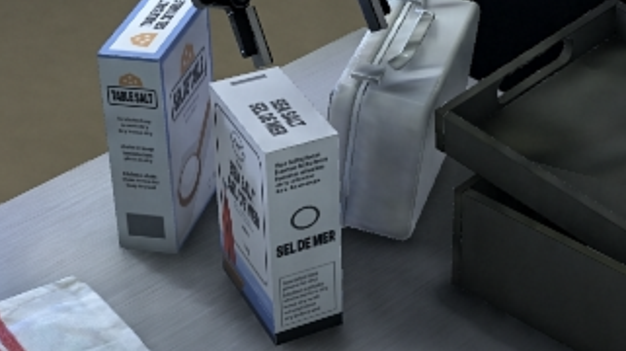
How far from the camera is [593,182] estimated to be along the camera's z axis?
3.388 ft

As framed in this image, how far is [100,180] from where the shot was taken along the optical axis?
121.2 centimetres

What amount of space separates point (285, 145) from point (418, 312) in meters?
0.184

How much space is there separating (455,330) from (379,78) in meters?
0.190

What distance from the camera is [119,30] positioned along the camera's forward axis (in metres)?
1.068

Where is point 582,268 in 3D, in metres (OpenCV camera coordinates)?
(0.178, 0.062, 0.981)

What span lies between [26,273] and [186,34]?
0.700 ft

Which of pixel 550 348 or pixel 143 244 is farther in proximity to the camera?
pixel 143 244

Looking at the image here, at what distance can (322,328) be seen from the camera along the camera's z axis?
41.19 inches

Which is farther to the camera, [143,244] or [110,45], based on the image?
[143,244]

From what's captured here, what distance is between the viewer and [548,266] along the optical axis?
1.003m

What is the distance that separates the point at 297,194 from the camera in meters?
0.974

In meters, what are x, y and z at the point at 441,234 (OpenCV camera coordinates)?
(0.098, 0.046, 1.138)

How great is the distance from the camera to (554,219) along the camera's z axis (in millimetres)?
1015

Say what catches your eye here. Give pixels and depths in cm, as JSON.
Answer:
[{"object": "sea salt box", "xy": [285, 199], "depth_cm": 97.3}]

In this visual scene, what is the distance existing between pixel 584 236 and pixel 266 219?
21.6cm

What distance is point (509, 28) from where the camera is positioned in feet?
4.184
